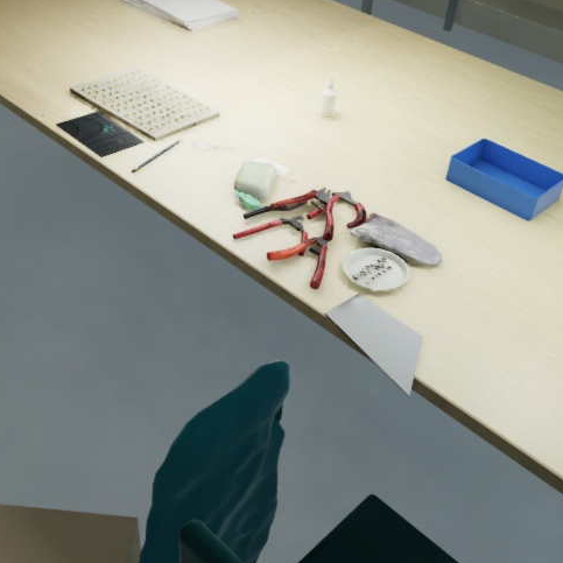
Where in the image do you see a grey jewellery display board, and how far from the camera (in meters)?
[157,134], 1.599 meters

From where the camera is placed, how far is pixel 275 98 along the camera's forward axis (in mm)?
1810

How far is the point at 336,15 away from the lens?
230.7cm

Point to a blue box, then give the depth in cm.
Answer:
[511,170], 159.7 cm

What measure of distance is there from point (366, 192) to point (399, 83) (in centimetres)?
58.0

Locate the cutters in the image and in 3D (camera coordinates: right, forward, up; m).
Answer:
(311,194), at (0.060, 1.435, 0.173)

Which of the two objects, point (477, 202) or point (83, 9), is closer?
point (477, 202)

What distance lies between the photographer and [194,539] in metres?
0.78

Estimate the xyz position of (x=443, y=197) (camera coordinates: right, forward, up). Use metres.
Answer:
(0.340, 1.509, 0.176)

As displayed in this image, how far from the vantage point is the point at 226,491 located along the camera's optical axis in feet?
3.38

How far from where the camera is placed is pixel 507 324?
1.21 meters

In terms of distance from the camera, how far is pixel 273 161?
1570 millimetres

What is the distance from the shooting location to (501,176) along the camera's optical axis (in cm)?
158.9

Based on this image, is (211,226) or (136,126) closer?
(211,226)

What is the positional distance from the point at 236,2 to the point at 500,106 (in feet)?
3.12

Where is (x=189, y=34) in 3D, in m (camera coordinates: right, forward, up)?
(-0.264, 2.087, 0.710)

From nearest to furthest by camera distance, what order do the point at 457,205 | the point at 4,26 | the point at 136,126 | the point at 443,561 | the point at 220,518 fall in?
the point at 220,518 → the point at 443,561 → the point at 457,205 → the point at 136,126 → the point at 4,26

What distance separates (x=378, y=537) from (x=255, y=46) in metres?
1.41

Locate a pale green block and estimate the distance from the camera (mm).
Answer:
(251,174), 1463 mm

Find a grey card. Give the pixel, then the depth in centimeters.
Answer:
(392, 336), 116.5 centimeters

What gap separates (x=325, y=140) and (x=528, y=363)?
74.8cm

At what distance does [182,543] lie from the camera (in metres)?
0.79
